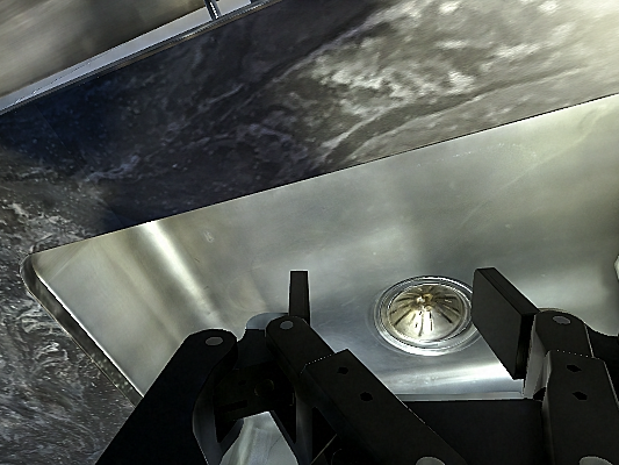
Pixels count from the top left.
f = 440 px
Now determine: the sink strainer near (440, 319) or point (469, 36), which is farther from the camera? sink strainer near (440, 319)
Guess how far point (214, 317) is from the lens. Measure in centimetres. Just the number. 53.1
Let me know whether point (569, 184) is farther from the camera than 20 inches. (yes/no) no
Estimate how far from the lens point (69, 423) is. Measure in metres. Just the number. 0.445
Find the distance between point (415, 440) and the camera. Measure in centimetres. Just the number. 7.3
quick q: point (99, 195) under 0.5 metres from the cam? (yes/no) yes
